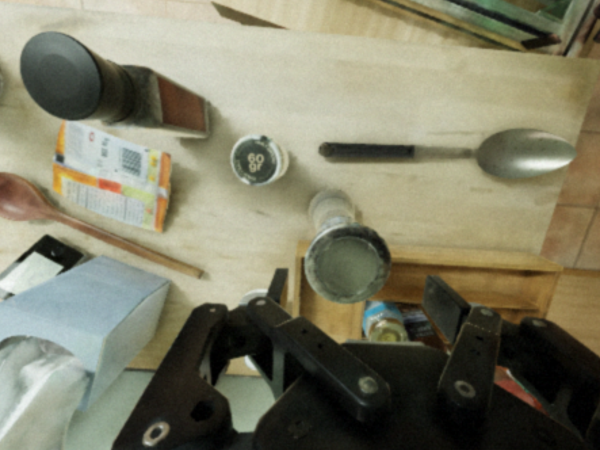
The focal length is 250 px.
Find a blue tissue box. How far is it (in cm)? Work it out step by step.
Location: (87, 296)
Edge pixels: (33, 286), (137, 353)
Span in pixels = √((137 − 33)² + (353 − 286)²) = 124 px
Actual span ≈ 15.5 cm
Depth = focal length × actual span ÷ span in pixels = 250 × 15.5 ÷ 124 = 31.2 cm
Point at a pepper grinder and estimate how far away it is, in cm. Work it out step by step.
Location: (347, 248)
Edge pixels: (308, 246), (387, 246)
Span in pixels = 387 − 308 = 79 px
Actual span ≈ 5.6 cm
Depth = focal length × actual span ÷ span in pixels = 250 × 5.6 ÷ 79 = 17.7 cm
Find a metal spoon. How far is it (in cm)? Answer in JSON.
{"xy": [508, 156], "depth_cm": 34.0}
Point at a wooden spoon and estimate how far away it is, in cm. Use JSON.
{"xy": [16, 193], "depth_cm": 35.2}
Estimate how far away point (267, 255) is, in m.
0.384
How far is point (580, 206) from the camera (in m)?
1.312
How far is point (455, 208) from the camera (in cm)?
36.8
